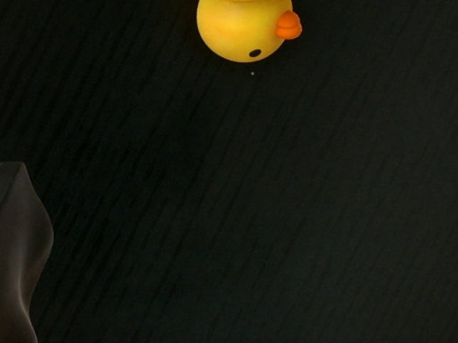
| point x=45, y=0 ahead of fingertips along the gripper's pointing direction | 0.106 m. |
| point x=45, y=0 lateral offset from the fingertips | Left 0.062 m. |
